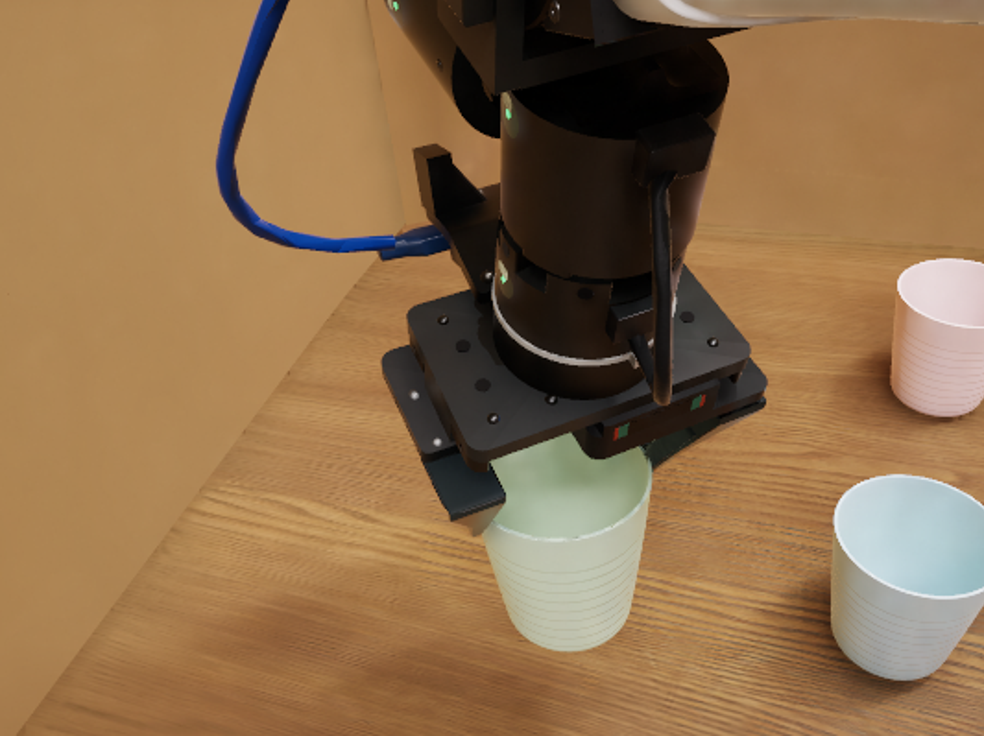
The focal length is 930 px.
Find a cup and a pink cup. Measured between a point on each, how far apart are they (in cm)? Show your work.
Cup: at (922, 570), depth ≈ 49.0 cm
Pink cup: at (968, 307), depth ≈ 61.9 cm
Gap in the image plane ≈ 17.4 cm
Depth gap = 61.9 - 49.0 = 12.9 cm
Total distance = √(gap in the image plane² + depth gap²) = √(17.4² + 12.9²) = 21.7 cm
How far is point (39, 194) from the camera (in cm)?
46.7
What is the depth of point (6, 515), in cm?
47.1
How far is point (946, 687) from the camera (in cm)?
46.8
